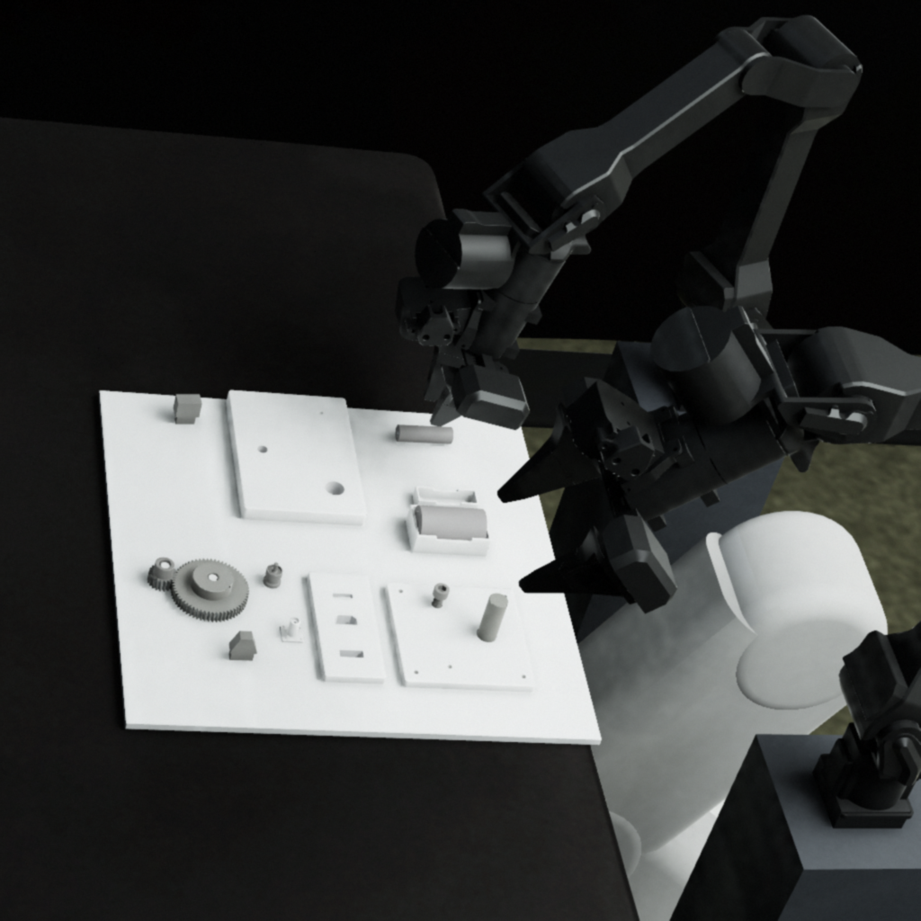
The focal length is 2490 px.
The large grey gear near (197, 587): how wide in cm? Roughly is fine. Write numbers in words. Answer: Six centimetres
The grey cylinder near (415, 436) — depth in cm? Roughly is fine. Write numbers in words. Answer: Two hundred twenty-one centimetres
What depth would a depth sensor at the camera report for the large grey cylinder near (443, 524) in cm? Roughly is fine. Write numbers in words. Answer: Two hundred eleven centimetres
